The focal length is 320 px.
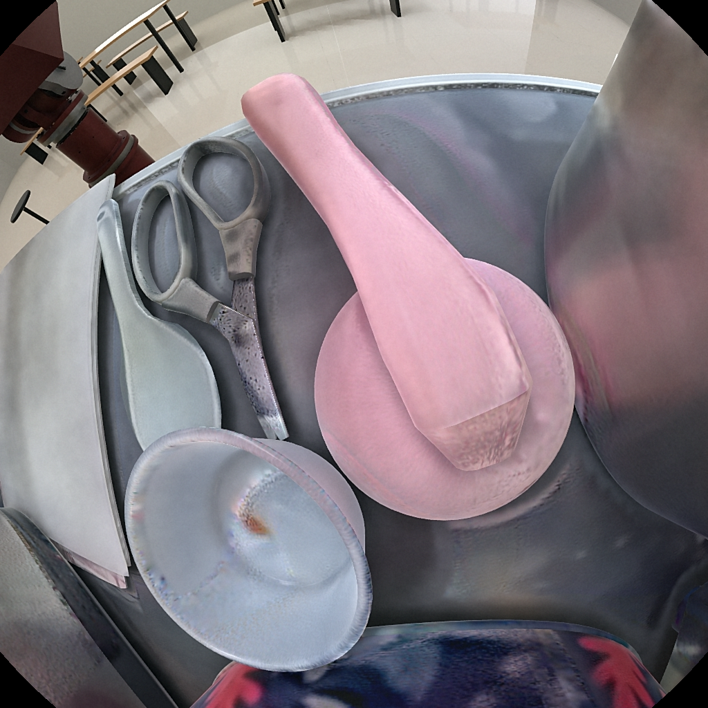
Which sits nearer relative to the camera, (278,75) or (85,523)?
(278,75)

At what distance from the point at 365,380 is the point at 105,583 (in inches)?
10.16

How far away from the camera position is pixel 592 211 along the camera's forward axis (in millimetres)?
69

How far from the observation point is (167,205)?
15.6 cm

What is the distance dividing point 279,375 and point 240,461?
0.042 metres

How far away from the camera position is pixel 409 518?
0.116 metres

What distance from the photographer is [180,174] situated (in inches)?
5.56

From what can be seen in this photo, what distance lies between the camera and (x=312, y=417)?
0.128 meters

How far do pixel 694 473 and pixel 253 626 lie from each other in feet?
0.506

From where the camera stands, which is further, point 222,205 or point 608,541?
point 222,205

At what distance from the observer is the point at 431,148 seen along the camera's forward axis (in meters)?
0.132

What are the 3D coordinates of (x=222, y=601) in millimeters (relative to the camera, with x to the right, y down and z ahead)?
(-55, 103, 97)

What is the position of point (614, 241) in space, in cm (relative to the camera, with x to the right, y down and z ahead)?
(6.8, -2.9, 6.0)

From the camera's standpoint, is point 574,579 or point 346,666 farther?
point 574,579

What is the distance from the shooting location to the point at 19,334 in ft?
0.561

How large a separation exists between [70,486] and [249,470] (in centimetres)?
15.9

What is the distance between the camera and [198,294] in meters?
0.131
